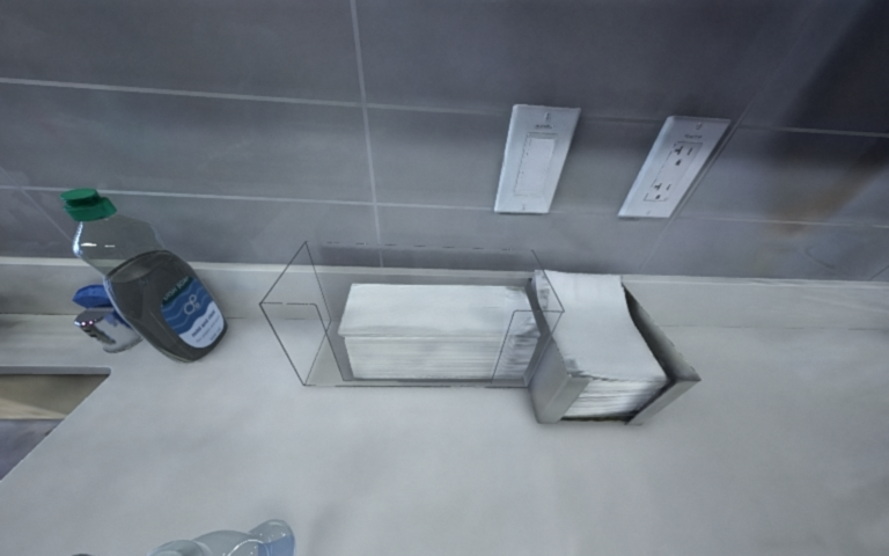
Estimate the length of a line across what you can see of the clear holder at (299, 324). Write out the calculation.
Physical span: about 30.3 cm
Edge pixels: (263, 311), (557, 323)
Apparent span = sqrt((557 - 263)^2 + (323 - 311)^2) = 294 px
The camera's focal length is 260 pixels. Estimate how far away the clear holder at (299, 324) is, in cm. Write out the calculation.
Distance from the camera = focal length * physical span / apparent span = 260 * 30.3 / 294 = 26.8 cm
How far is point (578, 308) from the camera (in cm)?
34.7
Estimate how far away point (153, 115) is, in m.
0.261
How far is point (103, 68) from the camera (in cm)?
23.8
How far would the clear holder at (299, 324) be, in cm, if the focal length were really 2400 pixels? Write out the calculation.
Distance from the camera = focal length * physical span / apparent span = 2400 * 30.3 / 294 = 247.3 cm
